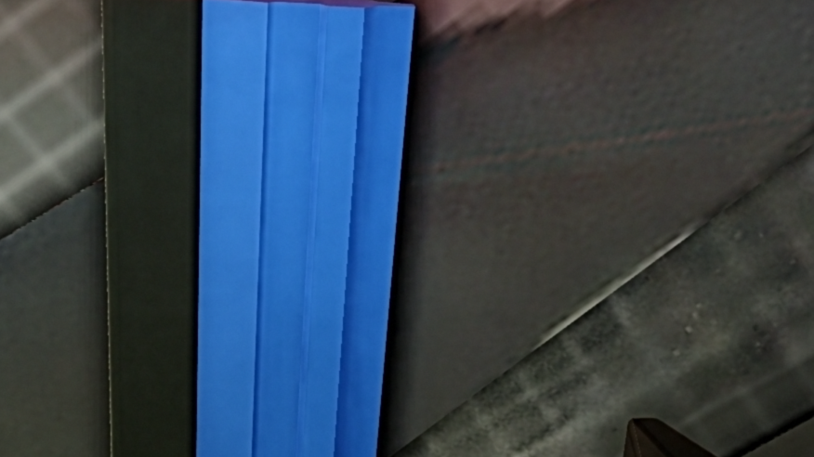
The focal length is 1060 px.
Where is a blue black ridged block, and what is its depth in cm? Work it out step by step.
Pixel: (254, 389)
Opposite edges: (107, 278), (390, 291)
Span in the image = sqrt((390 - 107)^2 + (291 - 278)^2) = 283 px
True span: about 4.2 cm
Distance = focal length * true span / span in the image = 1060 * 4.2 / 283 = 15.7 cm
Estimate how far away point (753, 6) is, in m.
0.15
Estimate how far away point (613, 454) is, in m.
0.18
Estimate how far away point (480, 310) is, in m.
0.17
